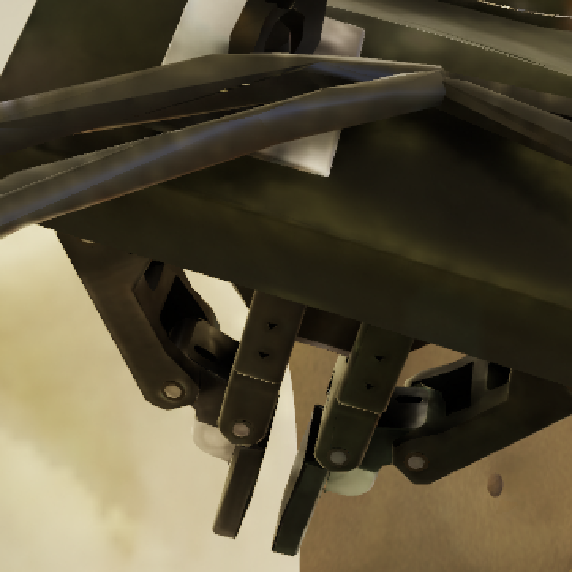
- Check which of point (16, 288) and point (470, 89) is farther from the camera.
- point (16, 288)
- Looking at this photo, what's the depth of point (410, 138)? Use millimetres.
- 199 millimeters
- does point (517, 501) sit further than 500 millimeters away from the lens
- yep
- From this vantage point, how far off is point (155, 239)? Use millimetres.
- 203 millimeters
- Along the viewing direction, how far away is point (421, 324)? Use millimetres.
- 204 millimeters
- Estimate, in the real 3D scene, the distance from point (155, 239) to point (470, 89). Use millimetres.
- 49 millimeters
